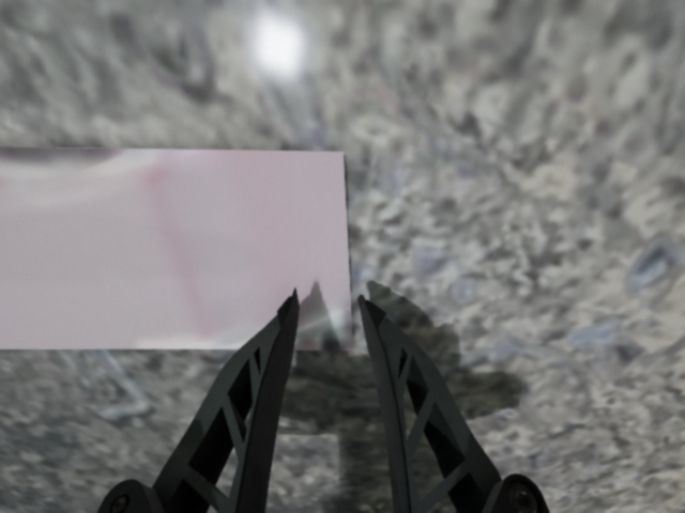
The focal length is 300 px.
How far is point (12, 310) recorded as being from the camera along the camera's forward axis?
0.489 feet

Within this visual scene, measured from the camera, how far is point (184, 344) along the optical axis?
6.17 inches

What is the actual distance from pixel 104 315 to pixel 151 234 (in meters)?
0.055

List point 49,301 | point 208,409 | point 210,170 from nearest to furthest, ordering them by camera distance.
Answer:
1. point 208,409
2. point 210,170
3. point 49,301

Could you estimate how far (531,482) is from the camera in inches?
2.27

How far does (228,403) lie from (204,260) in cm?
7.9

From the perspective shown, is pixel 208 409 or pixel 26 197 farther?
pixel 26 197

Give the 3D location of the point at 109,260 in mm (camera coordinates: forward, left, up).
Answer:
(139, 109, -2)

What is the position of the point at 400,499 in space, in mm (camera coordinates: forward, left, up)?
(69, -14, -56)

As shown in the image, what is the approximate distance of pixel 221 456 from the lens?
0.083 metres

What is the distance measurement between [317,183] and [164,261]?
0.081 metres

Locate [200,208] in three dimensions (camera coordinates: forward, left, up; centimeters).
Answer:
(13.0, 6.2, 2.1)

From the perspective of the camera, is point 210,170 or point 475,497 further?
point 210,170

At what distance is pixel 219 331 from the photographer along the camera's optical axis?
15.4 centimetres

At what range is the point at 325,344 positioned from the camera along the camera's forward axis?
0.157 m

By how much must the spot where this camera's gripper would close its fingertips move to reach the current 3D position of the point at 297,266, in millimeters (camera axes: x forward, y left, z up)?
(21, 19, 12)

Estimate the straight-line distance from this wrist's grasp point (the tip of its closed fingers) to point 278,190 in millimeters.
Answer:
52

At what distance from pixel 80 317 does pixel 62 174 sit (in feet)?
0.236

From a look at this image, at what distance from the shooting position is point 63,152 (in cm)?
12.2

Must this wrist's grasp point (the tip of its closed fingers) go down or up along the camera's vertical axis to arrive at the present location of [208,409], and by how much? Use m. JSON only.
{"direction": "down", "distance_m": 0.023}

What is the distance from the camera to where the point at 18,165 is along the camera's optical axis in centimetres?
12.3

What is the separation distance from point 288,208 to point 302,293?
0.042 metres

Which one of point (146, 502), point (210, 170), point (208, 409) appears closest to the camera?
point (146, 502)

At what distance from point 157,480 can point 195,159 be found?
108mm

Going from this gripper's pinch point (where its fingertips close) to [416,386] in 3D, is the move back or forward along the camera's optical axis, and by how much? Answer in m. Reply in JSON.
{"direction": "back", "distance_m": 0.028}

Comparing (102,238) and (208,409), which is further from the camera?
(102,238)

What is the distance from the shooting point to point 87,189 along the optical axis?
12.7cm
